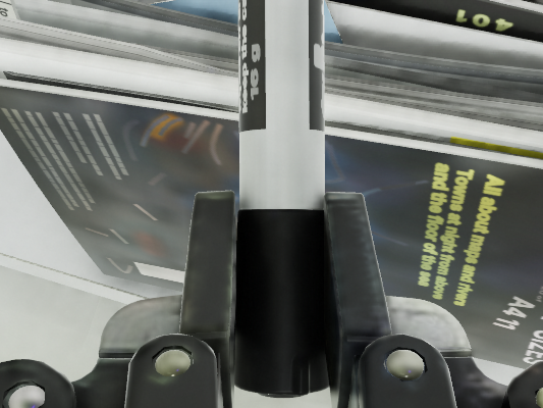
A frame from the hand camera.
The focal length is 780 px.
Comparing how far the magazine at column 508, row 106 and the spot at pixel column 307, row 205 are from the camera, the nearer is the spot at pixel column 307, row 205.
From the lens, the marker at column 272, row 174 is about 13.6 cm away.
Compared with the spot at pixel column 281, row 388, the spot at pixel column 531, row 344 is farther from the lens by 27.6 cm.
